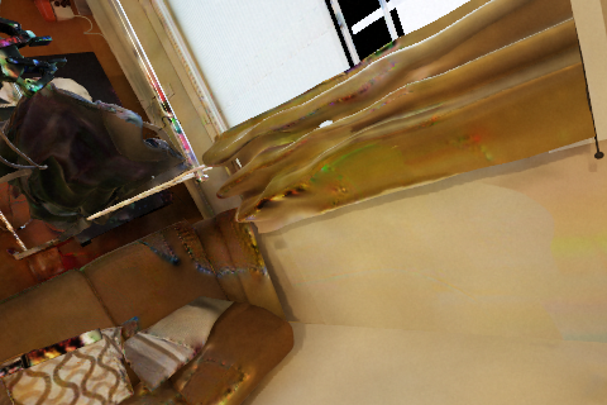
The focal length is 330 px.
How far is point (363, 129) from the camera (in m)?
1.361
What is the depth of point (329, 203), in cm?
163.0
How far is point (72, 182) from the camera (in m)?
1.047
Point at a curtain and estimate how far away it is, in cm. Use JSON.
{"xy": [501, 103], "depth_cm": 100.6}
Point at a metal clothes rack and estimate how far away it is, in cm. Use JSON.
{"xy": [130, 34], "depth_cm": 72.6}
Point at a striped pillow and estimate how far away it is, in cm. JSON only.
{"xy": [142, 353], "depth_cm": 162.2}
